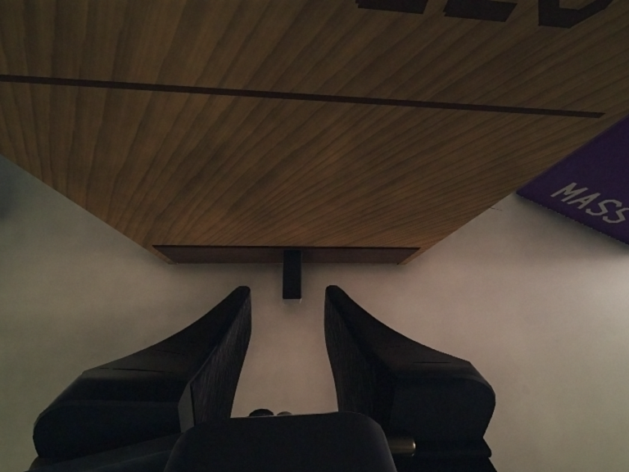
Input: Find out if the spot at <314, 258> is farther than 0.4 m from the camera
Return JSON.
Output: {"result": false}
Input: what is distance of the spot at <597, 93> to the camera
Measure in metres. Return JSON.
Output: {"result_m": 0.054}
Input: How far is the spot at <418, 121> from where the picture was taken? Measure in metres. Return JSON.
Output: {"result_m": 0.060}
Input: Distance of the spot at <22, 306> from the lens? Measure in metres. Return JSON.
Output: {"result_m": 0.145}
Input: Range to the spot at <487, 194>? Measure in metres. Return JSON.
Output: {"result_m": 0.091}
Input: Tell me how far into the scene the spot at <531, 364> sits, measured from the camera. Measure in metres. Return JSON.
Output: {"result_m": 0.158}
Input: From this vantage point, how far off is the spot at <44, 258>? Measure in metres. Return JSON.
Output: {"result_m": 0.156}
